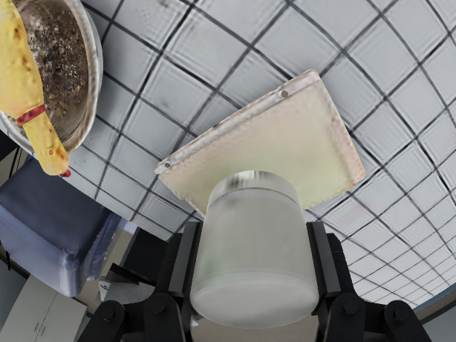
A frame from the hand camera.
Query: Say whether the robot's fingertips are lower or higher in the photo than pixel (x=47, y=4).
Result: Lower
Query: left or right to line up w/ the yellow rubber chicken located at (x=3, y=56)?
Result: Left
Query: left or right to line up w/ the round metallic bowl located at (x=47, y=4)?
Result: Left
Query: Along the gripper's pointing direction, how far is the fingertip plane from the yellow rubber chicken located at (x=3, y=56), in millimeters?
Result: Approx. 27 mm
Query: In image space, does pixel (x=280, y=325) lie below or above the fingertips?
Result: Below
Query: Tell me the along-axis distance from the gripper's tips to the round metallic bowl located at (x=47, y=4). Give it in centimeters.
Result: Approx. 7.8 cm
